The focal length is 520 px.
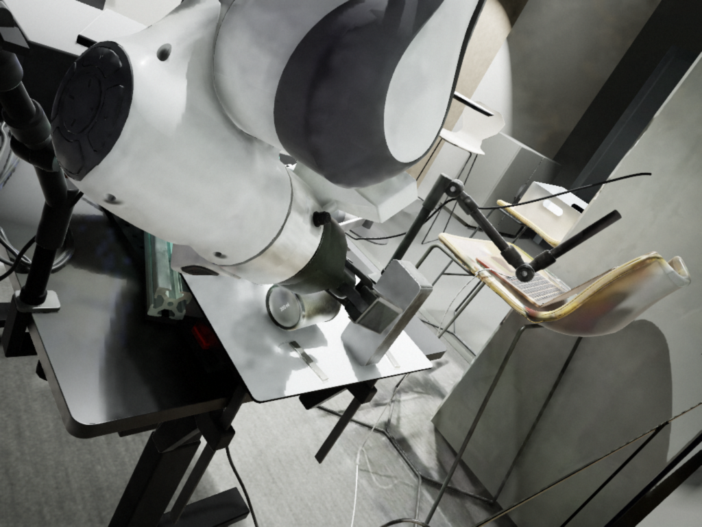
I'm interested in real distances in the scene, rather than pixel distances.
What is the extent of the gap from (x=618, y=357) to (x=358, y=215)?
144.8 cm

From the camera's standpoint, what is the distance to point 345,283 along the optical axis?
451 mm

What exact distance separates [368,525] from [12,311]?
1222 millimetres

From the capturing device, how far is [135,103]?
0.246m

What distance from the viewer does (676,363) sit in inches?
57.05

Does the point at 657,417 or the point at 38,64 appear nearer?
the point at 38,64

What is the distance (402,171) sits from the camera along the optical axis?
0.928 ft

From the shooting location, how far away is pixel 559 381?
1636mm

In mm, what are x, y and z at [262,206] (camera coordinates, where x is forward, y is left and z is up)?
(332, 57, 37)

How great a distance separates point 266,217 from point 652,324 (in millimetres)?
1500

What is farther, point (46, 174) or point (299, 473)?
point (299, 473)

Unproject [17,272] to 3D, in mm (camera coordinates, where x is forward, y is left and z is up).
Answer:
(544, 351, -10)

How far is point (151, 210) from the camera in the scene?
11.05 inches

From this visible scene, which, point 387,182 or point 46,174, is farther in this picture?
point 46,174

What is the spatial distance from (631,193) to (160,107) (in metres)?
1.614

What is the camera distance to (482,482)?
184.2 centimetres

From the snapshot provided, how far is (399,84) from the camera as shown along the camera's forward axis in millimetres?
241
